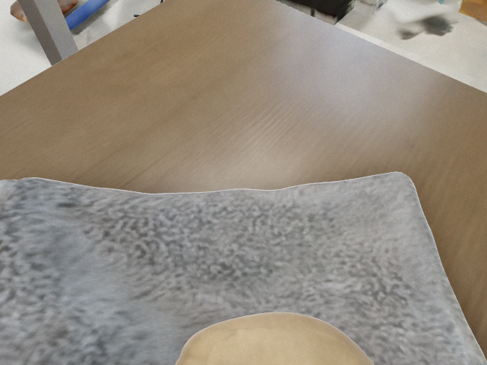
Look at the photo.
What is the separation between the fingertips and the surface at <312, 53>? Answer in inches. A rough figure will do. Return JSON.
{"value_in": 8}
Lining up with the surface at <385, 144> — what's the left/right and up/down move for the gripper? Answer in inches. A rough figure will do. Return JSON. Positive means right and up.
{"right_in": 2, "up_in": 1}
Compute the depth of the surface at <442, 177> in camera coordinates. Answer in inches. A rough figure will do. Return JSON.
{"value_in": 8}
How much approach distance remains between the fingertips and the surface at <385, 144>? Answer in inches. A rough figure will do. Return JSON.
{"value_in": 5}
